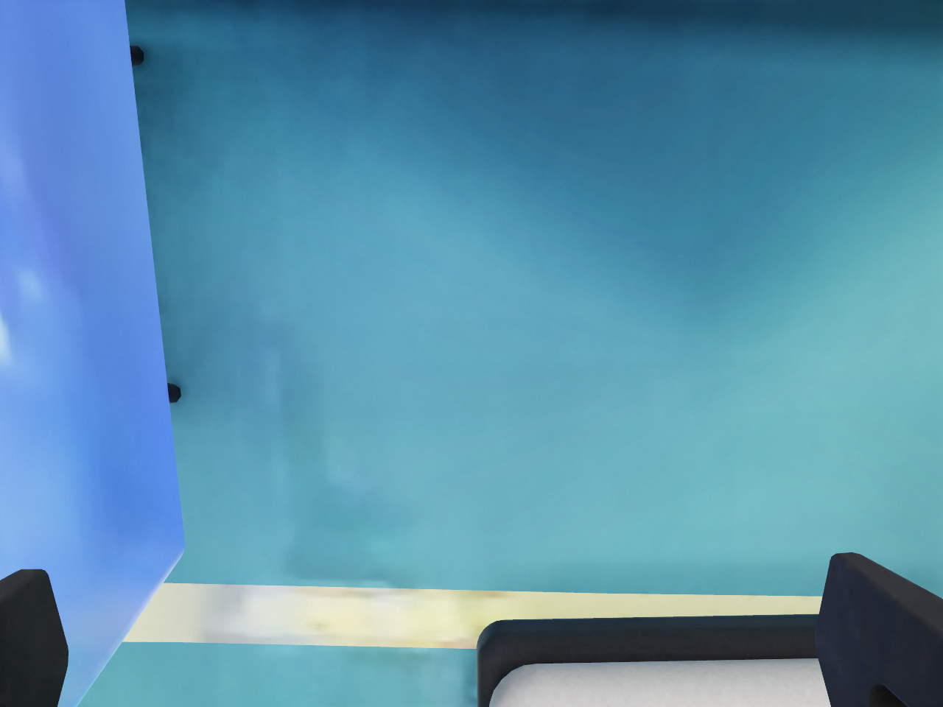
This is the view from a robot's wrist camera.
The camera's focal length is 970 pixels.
Prompt: What's the distance from the claw tips to pixel [5, 481]?
Response: Roughly 323 mm.

Prompt: What's the distance from the claw tips to pixel [46, 439]?
Response: Roughly 361 mm.

Prompt: What's the distance from the claw tips to pixel [4, 71]?
Response: Roughly 389 mm.

